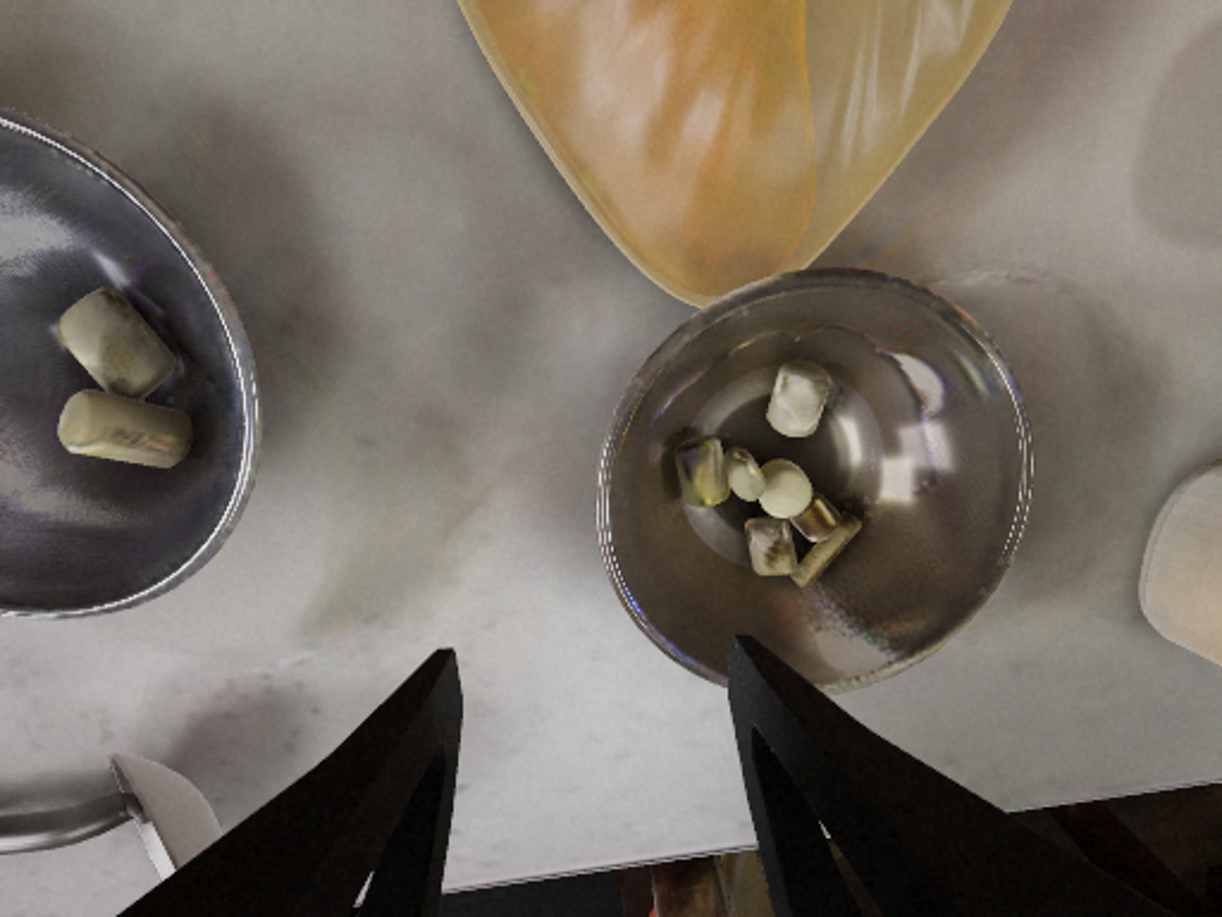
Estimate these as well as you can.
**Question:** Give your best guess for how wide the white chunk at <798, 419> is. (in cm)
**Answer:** 1.9 cm

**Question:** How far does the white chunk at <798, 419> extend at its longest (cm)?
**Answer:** 2.7 cm

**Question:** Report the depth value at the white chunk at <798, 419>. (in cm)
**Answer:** 23.1 cm

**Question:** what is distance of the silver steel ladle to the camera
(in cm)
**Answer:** 22.3 cm

